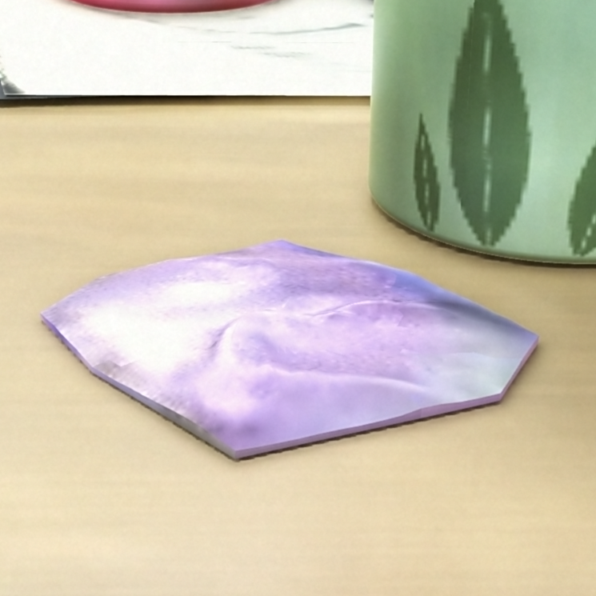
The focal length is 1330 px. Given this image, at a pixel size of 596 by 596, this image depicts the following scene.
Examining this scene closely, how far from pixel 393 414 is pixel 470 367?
0.067 ft

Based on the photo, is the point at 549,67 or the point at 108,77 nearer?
the point at 549,67

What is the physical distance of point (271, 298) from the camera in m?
0.26

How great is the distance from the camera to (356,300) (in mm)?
253

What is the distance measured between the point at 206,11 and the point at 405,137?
20.9 centimetres

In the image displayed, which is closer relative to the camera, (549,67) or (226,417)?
(226,417)

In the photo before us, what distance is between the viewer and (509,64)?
268 millimetres

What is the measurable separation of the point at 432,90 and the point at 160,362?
8.9 cm

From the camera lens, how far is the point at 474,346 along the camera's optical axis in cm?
24.2

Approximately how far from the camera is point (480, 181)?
281mm

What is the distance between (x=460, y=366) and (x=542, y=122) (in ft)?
0.21

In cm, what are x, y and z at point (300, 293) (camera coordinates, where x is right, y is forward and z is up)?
(0.0, 25.7, 0.1)

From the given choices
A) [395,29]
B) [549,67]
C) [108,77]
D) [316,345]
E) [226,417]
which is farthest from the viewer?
[108,77]

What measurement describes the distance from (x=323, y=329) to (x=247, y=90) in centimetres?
16.3

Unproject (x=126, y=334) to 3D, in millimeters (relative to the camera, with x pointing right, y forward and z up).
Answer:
(-32, 245, -7)

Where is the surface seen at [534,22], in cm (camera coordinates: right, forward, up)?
(4.7, 26.3, 5.5)

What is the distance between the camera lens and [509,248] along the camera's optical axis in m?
0.28

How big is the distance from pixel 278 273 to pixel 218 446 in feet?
0.19

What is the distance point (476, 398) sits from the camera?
0.749 feet

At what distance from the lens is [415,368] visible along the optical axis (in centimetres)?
23.4

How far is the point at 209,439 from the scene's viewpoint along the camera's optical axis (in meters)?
0.22

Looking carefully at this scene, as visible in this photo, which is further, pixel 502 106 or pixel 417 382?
pixel 502 106

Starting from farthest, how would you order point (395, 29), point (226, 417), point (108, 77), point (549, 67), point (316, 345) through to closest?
point (108, 77) > point (395, 29) > point (549, 67) > point (316, 345) > point (226, 417)
